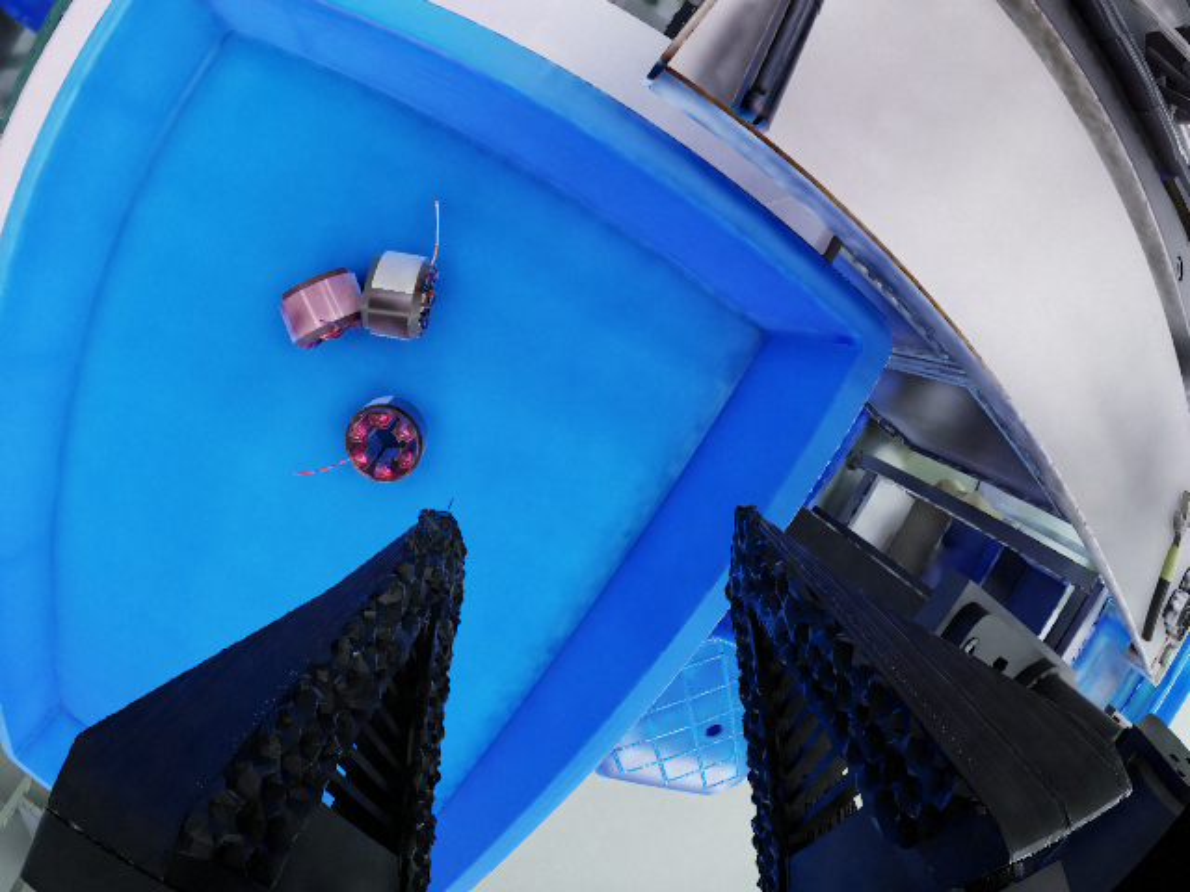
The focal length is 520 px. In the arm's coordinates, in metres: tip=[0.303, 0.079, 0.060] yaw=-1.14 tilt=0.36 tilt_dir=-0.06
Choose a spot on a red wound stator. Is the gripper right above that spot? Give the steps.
Red wound stator: at (417, 435)
Going straight down, the gripper lands at: (539, 395)
Offset right in the picture ≈ -0.056 m
Offset up in the picture ≈ -0.011 m
Picture right, in the arm's axes = (cos(yaw), sin(yaw)) = (cos(-1.14), sin(-1.14)) = (0.418, -0.909)
Picture up, in the arm's axes = (-sin(yaw), cos(yaw)) = (0.909, 0.418)
Move = offset right × picture right + offset up × picture up = -0.056 × (0.418, -0.909) + (-0.011) × (0.909, 0.418) = (-0.033, 0.046) m
Target = tip + move = (0.303, 0.079) + (-0.033, 0.046) = (0.270, 0.125) m
Distance to move = √((-0.033)² + 0.046²) = 0.057 m
Lined up (within 0.02 m)? 0.057 ≥ 0.02, so no
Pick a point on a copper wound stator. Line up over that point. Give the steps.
Copper wound stator: at (391, 313)
Going straight down, the gripper lands at: (539, 395)
Offset right in the picture ≈ -0.060 m
Offset up in the picture ≈ 0.042 m
Picture right, in the arm's axes = (cos(yaw), sin(yaw)) = (cos(-1.14), sin(-1.14)) = (0.418, -0.909)
Picture up, in the arm's axes = (-sin(yaw), cos(yaw)) = (0.909, 0.418)
Move = offset right × picture right + offset up × picture up = -0.060 × (0.418, -0.909) + 0.042 × (0.909, 0.418) = (0.013, 0.072) m
Target = tip + move = (0.303, 0.079) + (0.013, 0.072) = (0.316, 0.151) m
Distance to move = √(0.013² + 0.072²) = 0.073 m
Already lined up (within 0.02 m)? 0.073 ≥ 0.02, so no
